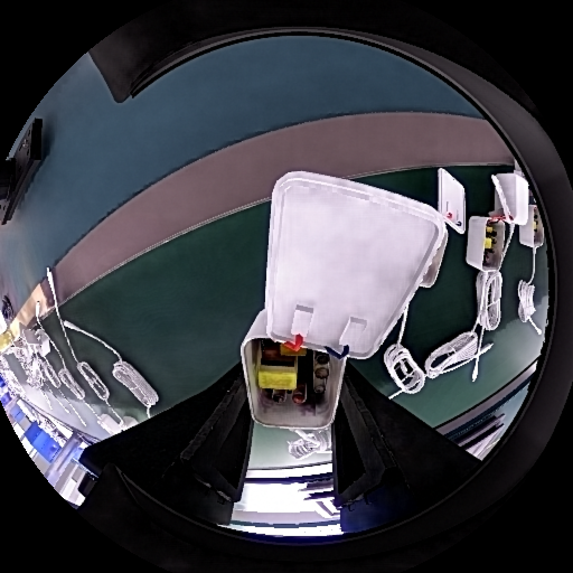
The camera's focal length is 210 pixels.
- Say whether the point at 357,200 sits closer to the lens than the point at 278,84 does. Yes or no?
- Yes.
- What distance is the point at 422,263 from the camera at?
- 0.034 m.
- Report the point-to-point distance between the point at 228,60 and the point at 278,84.
- 0.056 m.
- If I drew a straight line from the point at 199,310 to the point at 357,200, how long would it be?
- 0.174 m.
- What's the as-the-crow-flies distance from the point at 159,246 to the point at 422,263?
- 0.186 m.
- Please tell me the depth of the point at 228,60 as seen from the camera.
- 0.102 m.
